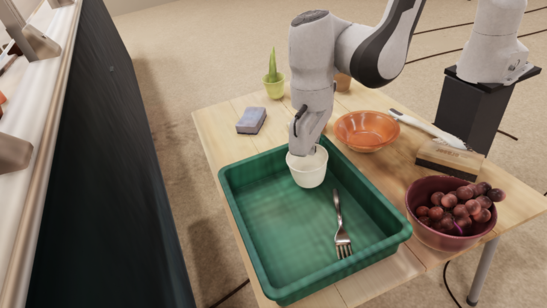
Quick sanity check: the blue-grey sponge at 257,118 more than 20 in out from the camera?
yes
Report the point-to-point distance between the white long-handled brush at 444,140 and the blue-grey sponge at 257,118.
approximately 19.5 in
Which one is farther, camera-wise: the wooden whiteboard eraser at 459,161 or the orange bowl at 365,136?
the orange bowl
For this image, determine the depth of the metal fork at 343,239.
approximately 23.3 in
